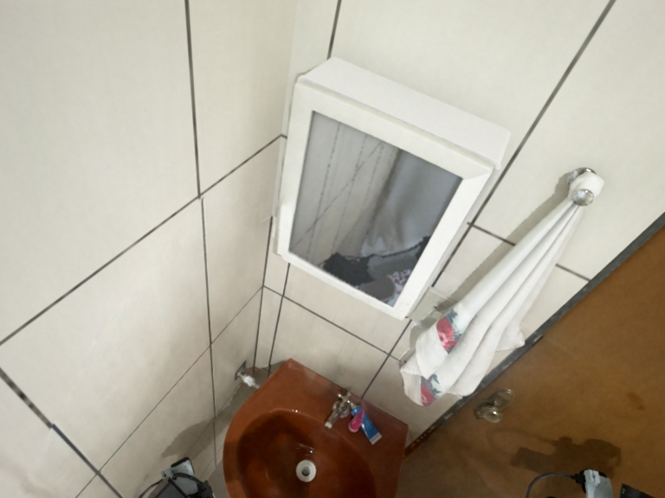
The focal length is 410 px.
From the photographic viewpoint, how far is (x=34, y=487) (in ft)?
1.976

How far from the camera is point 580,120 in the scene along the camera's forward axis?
0.532 metres

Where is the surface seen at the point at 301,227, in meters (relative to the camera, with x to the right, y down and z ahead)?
(-0.054, -0.038, 0.729)

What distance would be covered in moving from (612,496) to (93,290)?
971mm

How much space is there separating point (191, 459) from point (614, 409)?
119.2 centimetres

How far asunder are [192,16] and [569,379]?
0.894 meters

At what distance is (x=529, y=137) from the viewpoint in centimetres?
57.3

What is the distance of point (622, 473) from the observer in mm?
930

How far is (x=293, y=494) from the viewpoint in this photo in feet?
3.937

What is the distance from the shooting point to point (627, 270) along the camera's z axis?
2.079ft

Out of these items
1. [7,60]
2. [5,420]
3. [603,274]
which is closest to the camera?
[7,60]

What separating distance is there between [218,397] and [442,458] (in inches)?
28.08

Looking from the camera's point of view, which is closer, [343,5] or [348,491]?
[343,5]

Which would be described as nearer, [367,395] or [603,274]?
[603,274]

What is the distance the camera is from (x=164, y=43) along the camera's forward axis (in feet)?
1.387

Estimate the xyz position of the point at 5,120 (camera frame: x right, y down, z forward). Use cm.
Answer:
(-25.5, -10.0, 32.1)

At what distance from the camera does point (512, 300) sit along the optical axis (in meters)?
0.682
